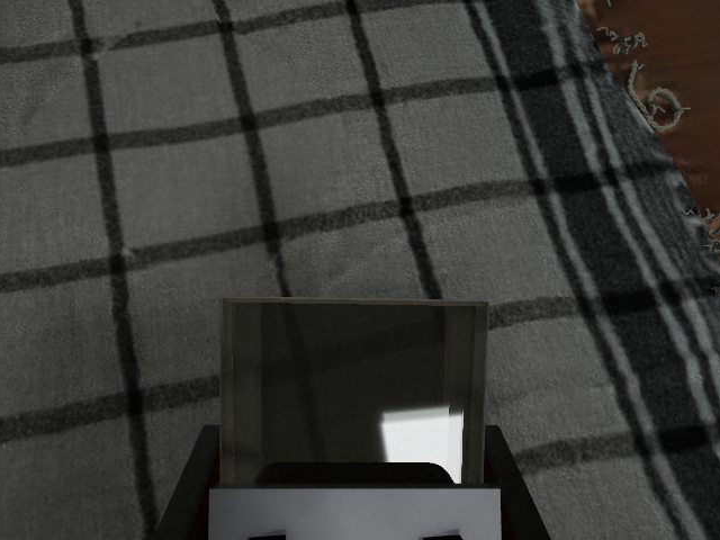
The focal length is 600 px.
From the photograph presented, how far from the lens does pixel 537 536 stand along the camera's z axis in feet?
0.377

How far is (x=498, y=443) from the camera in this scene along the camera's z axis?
0.466 feet

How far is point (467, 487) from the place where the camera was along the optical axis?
0.186 ft

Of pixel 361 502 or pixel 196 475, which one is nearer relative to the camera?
pixel 361 502

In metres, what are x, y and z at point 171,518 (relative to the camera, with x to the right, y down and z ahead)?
(-0.037, 0.049, 0.118)

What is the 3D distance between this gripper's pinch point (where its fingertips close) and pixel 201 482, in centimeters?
3.9

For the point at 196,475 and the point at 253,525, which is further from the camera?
the point at 196,475

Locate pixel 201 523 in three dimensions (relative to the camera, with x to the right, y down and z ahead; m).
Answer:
(-0.031, 0.050, 0.118)

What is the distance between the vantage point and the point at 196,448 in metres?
0.139

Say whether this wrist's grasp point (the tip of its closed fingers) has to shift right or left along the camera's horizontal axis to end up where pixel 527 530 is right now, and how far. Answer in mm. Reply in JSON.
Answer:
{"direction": "right", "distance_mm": 34}

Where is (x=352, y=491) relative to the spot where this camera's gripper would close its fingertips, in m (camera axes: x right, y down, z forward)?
(0.002, -0.026, -0.095)

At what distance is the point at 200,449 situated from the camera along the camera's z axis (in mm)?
139

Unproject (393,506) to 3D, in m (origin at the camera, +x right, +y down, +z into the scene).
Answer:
(0.003, 0.022, 0.056)

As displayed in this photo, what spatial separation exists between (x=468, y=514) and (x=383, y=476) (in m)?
0.013

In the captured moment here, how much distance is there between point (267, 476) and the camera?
6.6cm

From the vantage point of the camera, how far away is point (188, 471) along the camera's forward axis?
0.430ft

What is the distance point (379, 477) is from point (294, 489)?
1.3 cm

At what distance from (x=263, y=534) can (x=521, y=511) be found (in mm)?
81

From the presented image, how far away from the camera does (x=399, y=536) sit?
0.183 ft

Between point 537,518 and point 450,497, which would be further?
point 537,518

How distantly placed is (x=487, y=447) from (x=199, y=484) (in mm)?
65

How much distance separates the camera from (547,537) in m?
0.115

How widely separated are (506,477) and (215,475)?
6.3 centimetres
